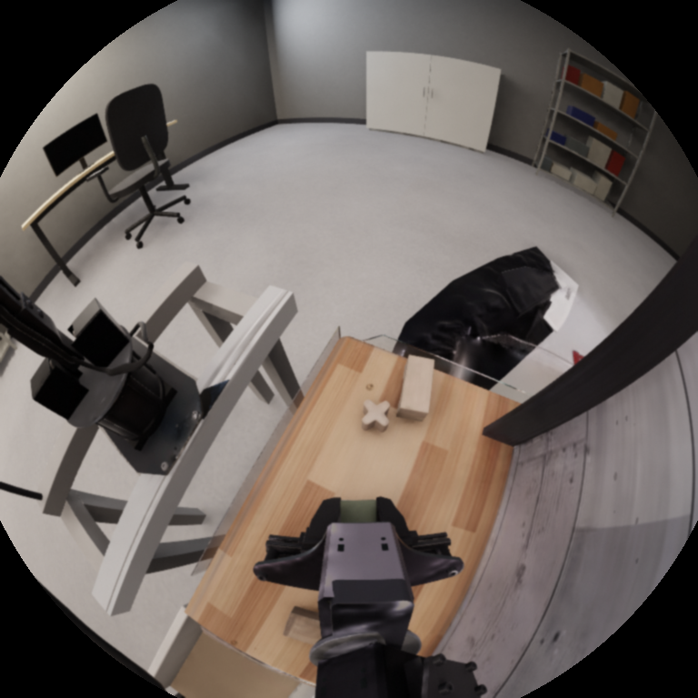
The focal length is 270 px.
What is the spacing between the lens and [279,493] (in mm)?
228

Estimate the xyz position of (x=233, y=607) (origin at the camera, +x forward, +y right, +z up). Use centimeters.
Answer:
(15.8, -11.4, -25.5)

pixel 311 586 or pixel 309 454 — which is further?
pixel 309 454

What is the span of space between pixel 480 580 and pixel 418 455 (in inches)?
5.75

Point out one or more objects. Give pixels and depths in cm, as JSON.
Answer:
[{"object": "plain wooden arch block", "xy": [407, 408], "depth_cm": 24.4}]

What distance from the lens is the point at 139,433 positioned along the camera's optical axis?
0.211 metres

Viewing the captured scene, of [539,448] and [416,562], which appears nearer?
[416,562]

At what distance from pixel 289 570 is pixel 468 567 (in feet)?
0.653

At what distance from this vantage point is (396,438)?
256 millimetres

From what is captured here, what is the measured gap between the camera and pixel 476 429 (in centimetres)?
25.6

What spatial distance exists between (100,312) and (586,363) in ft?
1.141

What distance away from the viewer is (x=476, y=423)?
26.0 centimetres

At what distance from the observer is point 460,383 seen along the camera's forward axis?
28.5 cm

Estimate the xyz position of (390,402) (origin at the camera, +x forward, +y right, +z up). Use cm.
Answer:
(27.7, 4.4, -5.6)

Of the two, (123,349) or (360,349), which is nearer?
(123,349)

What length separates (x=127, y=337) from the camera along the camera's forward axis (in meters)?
0.190

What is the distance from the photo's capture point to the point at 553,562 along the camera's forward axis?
0.096 meters

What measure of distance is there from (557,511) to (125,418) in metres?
0.374
